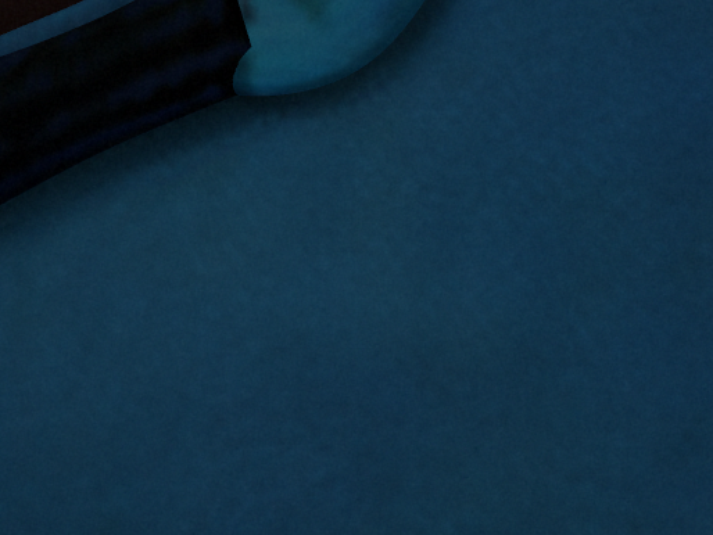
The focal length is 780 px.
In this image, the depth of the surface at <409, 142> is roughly 11.6 centimetres.
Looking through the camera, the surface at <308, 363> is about 10.7 centimetres away.
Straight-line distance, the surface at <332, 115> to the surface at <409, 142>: 1.2 centimetres.
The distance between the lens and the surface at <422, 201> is 11.4 centimetres.
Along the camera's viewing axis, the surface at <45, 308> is 11.1 centimetres out.
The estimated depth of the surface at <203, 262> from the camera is 11.2 centimetres.
